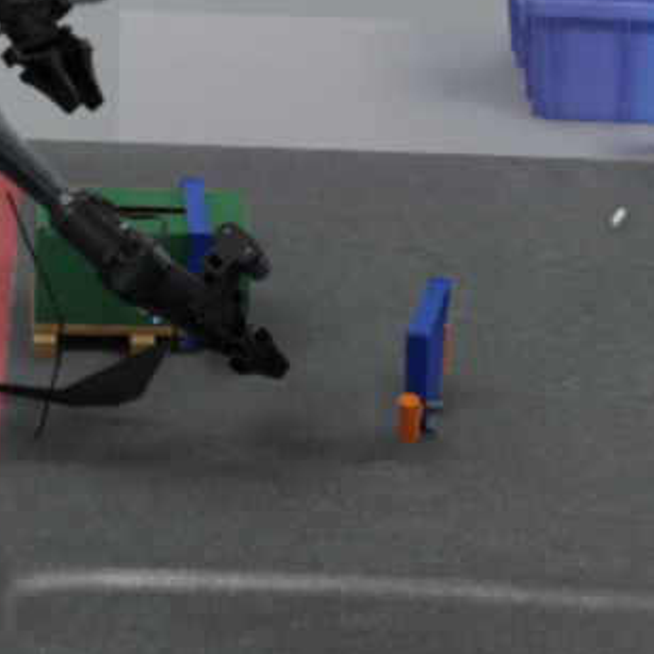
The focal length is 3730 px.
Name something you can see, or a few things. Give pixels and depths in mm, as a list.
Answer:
- blue bracket [433, 358]: 4173 mm
- blue crate [625, 18]: 5176 mm

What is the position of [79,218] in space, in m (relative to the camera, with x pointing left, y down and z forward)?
(0.258, -0.113, 3.883)

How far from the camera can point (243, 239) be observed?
156.88 inches

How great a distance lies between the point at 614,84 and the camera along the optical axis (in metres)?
5.236

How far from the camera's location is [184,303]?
3935mm

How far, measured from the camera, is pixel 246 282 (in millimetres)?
4254

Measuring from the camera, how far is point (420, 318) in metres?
4.063

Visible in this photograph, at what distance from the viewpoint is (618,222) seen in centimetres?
471.7

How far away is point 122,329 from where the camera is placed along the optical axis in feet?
13.980

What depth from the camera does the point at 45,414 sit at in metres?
4.027
